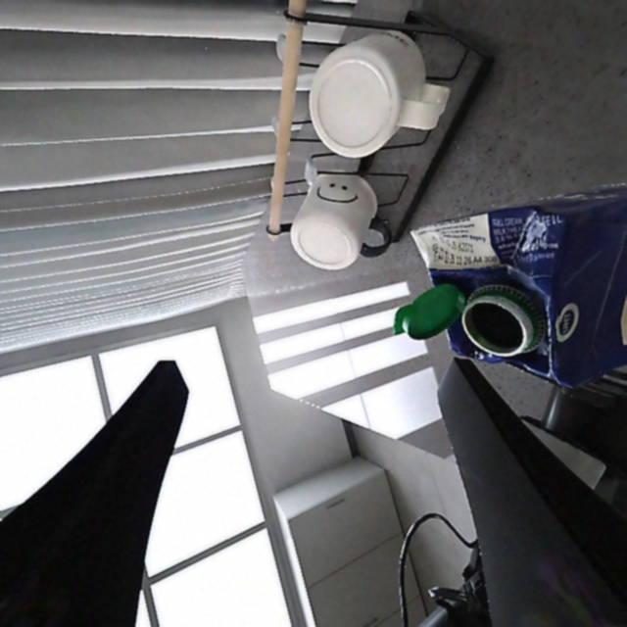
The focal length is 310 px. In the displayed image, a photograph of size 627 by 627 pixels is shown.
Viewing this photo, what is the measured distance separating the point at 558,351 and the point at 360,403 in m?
0.617

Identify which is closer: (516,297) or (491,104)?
(516,297)

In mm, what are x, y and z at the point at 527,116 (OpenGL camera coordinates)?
(186, 171, -269)

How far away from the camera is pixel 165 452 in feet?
0.346

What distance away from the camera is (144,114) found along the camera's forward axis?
1.694 ft

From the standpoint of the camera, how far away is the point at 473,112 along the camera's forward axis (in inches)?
12.26

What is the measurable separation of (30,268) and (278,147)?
3.458ft

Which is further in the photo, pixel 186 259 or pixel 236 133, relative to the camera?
pixel 186 259

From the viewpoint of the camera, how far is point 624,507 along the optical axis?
0.522 feet

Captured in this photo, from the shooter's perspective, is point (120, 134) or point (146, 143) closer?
point (120, 134)

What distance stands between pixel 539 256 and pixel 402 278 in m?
0.375

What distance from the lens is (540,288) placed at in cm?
10.4

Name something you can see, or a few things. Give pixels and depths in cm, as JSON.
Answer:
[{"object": "black wire cup rack", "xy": [281, 128], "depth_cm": 31.6}, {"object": "white mug", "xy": [336, 207], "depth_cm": 34.3}]

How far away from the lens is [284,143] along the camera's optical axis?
0.327 metres

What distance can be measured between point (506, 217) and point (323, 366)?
0.769m

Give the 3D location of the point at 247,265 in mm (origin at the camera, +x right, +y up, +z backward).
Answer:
(-313, 225, -1467)

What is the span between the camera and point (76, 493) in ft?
0.233

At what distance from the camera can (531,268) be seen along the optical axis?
0.343ft
